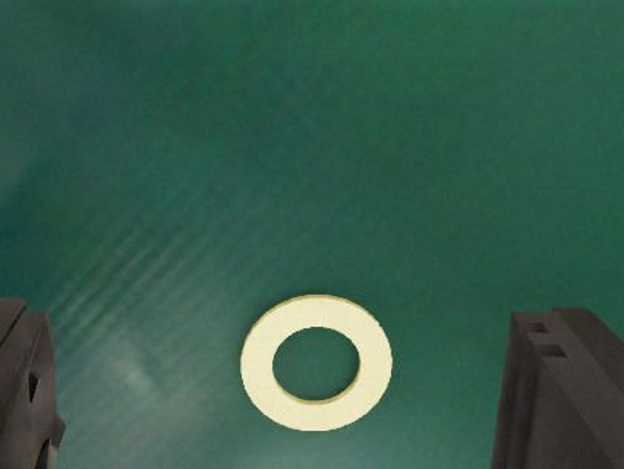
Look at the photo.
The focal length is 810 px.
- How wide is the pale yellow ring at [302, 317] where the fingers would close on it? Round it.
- 0.02 m
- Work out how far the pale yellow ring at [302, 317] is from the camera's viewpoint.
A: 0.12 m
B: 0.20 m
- A
